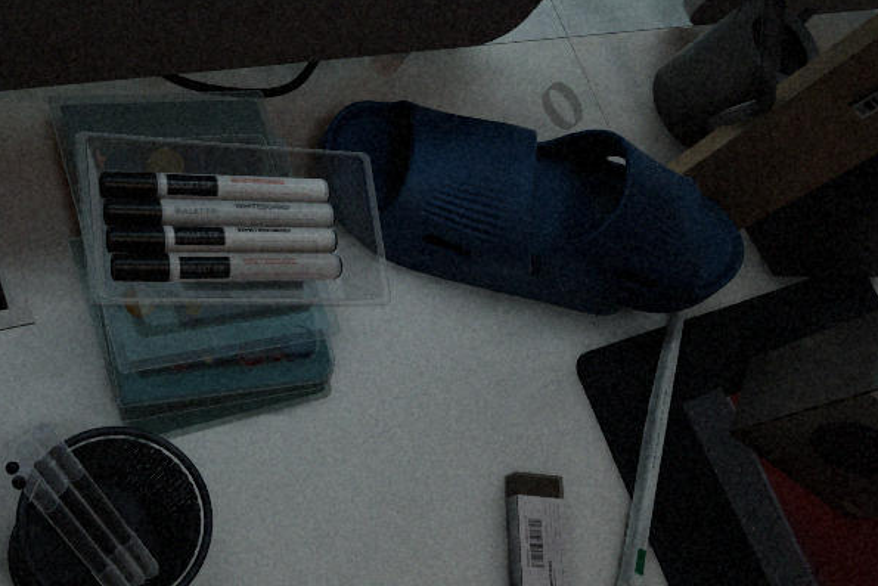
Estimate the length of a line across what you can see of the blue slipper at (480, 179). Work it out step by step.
Physical size ≈ 11.7 cm
Edge pixels: (457, 281), (495, 121)
Size in the image = √((495 − 457)² + (281 − 121)²) = 164 px
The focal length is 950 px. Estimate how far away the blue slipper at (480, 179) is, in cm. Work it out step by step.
Depth = focal length × physical size / size in the image = 950 × 11.7 / 164 = 67.8 cm
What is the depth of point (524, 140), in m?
0.666
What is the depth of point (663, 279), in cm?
68.1
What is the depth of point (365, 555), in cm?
59.8
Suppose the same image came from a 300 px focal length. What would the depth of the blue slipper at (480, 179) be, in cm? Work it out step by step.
Depth = focal length × physical size / size in the image = 300 × 11.7 / 164 = 21.4 cm
